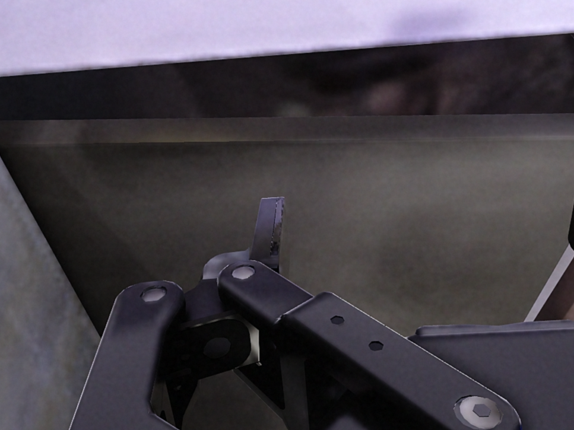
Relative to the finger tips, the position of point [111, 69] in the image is higher.
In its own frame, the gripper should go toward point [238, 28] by 5.6 centimetres to the left and 5.2 centimetres up.
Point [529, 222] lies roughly 23.9 centimetres from the fingertips.
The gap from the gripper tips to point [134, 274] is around 29.8 centimetres.
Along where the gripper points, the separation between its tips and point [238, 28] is 0.7 centimetres.
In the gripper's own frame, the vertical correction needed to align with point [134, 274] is 15.6 centimetres down.
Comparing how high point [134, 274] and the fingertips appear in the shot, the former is lower.
